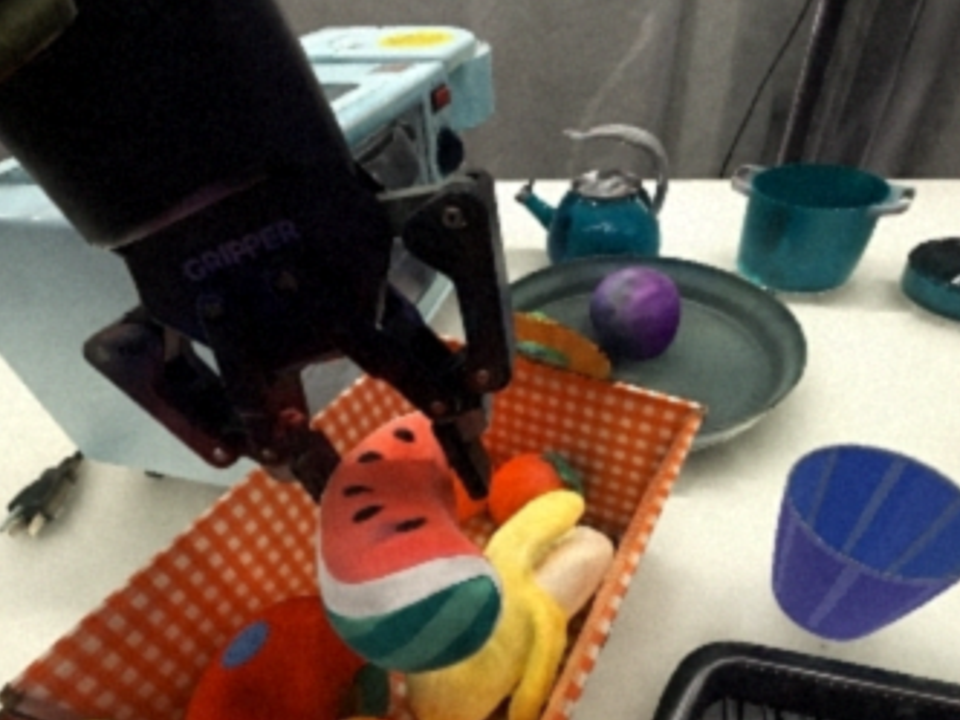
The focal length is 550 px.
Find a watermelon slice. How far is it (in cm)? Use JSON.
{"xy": [380, 527], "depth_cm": 16.0}
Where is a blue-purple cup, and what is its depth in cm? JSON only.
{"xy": [845, 533], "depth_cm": 30.1}
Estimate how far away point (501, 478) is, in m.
0.31
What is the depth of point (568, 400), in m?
0.31
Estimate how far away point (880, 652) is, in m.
0.28
